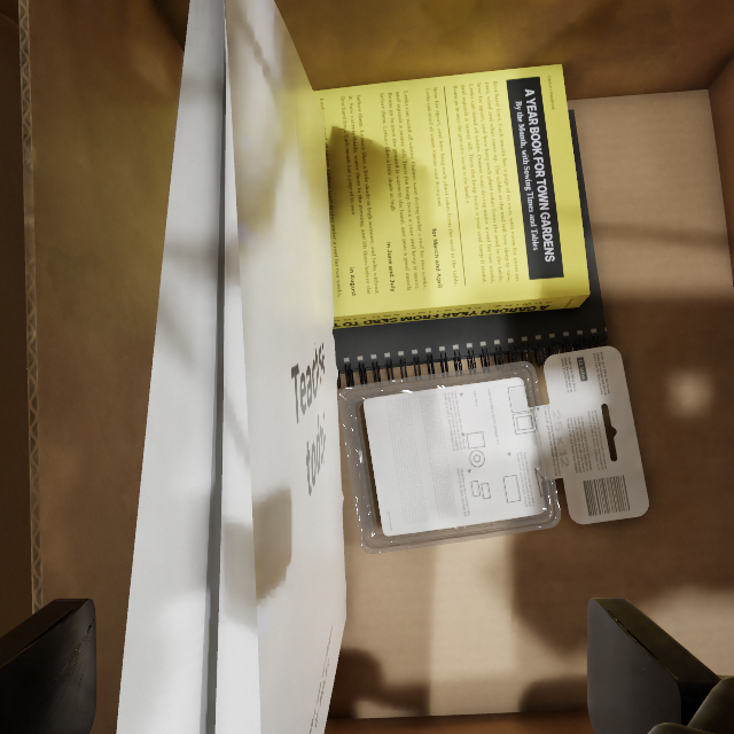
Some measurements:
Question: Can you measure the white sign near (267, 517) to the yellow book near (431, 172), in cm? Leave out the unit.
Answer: 27.2

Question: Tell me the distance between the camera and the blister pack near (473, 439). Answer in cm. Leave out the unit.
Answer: 41.5

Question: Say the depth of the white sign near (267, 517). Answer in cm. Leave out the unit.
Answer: 19.8

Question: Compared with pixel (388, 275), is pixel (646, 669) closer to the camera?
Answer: Yep.

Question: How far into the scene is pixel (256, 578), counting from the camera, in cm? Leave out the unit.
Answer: 18.9

